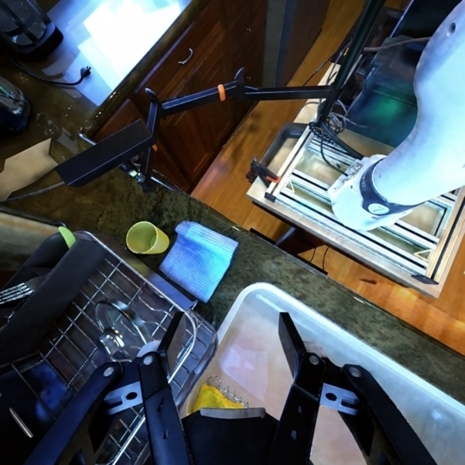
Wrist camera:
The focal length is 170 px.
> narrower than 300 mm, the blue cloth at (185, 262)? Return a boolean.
true
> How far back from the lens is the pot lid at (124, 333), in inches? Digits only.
12.2
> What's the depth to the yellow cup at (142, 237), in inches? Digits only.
17.5
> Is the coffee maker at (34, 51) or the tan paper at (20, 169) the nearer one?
tan paper
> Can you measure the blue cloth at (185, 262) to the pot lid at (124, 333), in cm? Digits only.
19.0
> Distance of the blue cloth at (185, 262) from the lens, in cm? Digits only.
44.8
